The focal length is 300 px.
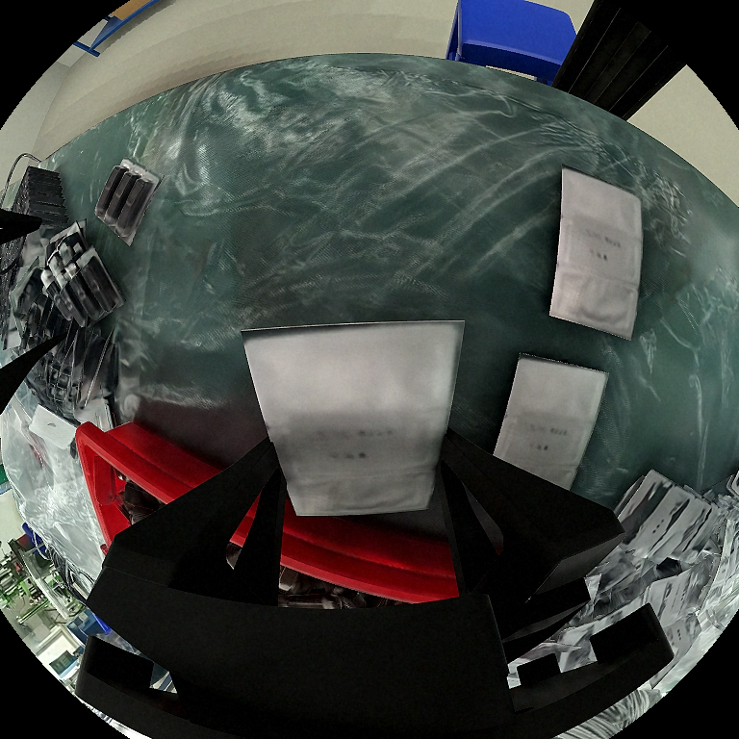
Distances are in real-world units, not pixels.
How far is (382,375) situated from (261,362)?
0.034m

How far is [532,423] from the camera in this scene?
0.479 feet

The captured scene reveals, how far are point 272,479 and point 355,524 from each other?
112 millimetres

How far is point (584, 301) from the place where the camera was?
129 millimetres

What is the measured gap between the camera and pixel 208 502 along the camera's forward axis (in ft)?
0.187

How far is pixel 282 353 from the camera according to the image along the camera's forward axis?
79 mm

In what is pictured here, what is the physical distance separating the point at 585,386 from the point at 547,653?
198 mm

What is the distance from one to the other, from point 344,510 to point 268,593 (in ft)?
0.171

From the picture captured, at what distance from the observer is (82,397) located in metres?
0.190

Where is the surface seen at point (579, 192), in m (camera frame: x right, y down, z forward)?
(0.115, -0.096, 0.118)

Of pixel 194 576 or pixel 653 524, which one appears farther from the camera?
pixel 653 524

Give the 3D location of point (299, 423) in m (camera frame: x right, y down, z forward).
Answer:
(-0.022, 0.017, 0.092)

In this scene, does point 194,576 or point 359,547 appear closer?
point 194,576

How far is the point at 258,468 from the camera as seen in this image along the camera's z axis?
80mm

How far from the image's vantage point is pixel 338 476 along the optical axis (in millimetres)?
107

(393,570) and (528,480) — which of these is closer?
(528,480)

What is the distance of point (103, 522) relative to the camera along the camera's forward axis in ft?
0.600
